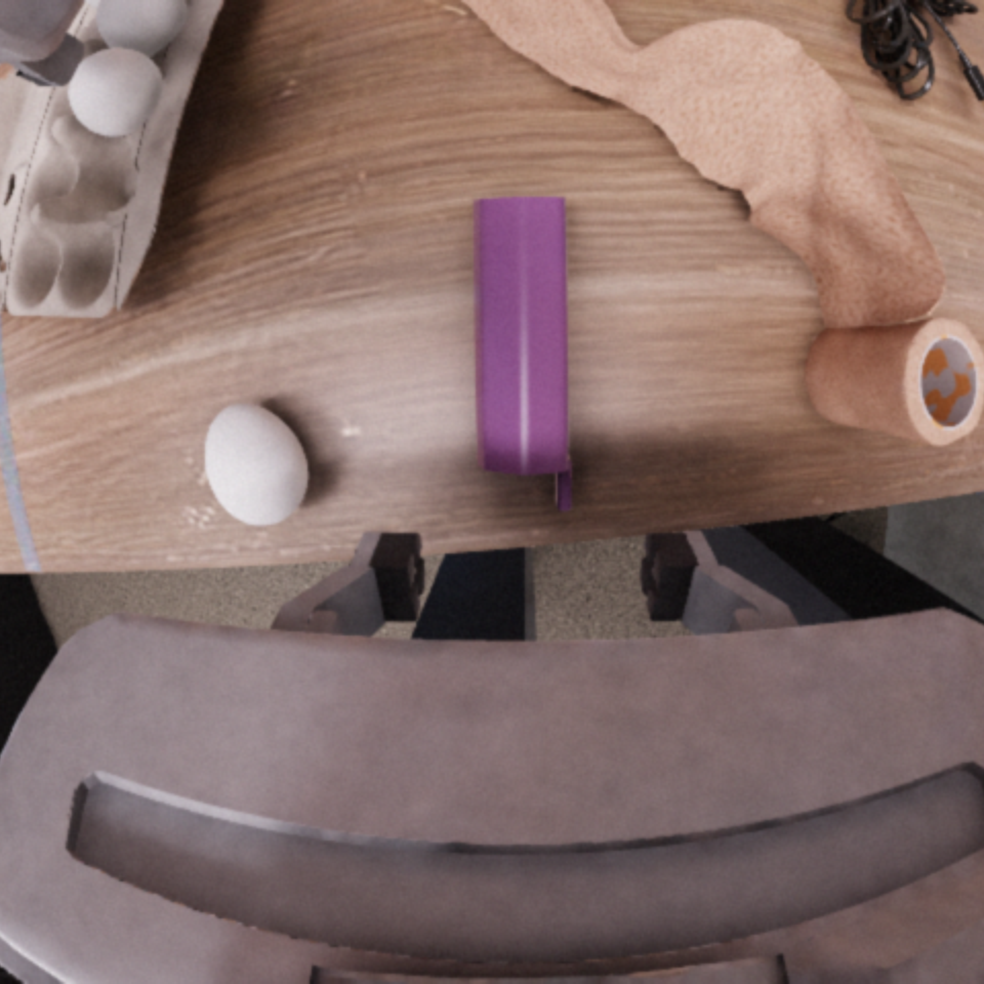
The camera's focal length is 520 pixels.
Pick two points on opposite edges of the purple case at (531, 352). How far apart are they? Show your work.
Actual size ≈ 3.7 cm
Edges: (475, 354), (567, 352)
Size in pixels = √((567 - 475)² + (354 - 352)²) = 92 px
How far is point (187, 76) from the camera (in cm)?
14.3
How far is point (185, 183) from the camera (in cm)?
19.5
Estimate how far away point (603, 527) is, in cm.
23.6
